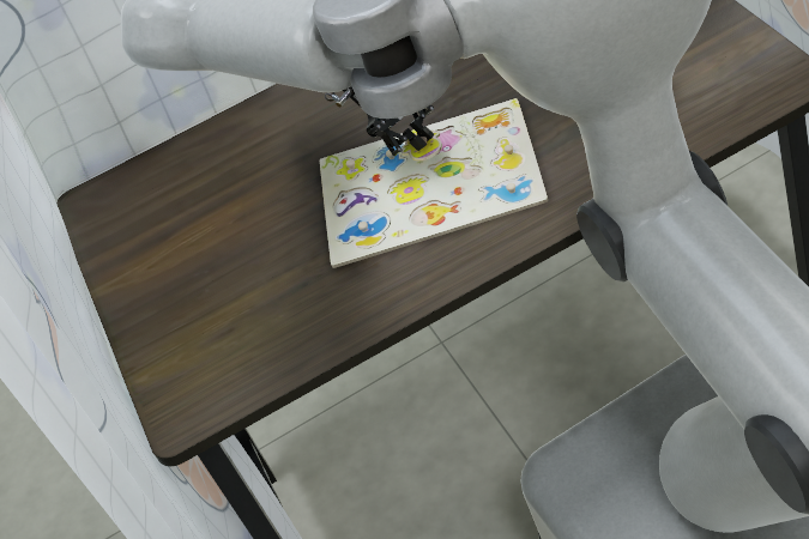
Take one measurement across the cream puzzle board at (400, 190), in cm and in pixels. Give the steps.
Real span ~ 29.9 cm
Edges: (325, 214), (533, 149)
Span in pixels = sqrt((533 - 325)**2 + (214 - 149)**2) = 218 px
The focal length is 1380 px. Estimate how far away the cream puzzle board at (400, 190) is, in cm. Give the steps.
Depth = focal length * real span / span in pixels = 1380 * 29.9 / 218 = 189.3 cm
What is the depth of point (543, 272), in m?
2.74
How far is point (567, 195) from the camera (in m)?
1.80
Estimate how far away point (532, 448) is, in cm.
244.4
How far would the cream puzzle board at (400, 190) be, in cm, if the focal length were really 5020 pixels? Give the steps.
Depth = focal length * real span / span in pixels = 5020 * 29.9 / 218 = 688.5 cm
